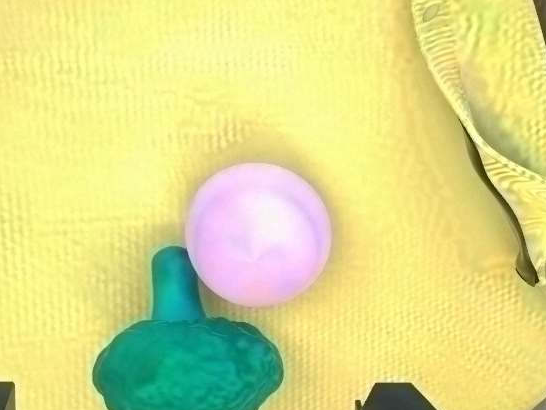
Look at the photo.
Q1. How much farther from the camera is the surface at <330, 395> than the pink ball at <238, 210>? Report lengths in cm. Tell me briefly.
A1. Depth difference is 5.3 cm.

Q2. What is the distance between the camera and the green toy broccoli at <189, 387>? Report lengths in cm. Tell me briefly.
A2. 26.6 cm, roughly.

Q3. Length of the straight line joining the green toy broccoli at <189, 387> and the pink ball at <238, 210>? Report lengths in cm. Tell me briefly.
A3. Looks like 5.0 cm.

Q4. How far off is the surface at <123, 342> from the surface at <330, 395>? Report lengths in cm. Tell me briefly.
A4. Roughly 7.7 cm in a straight line.

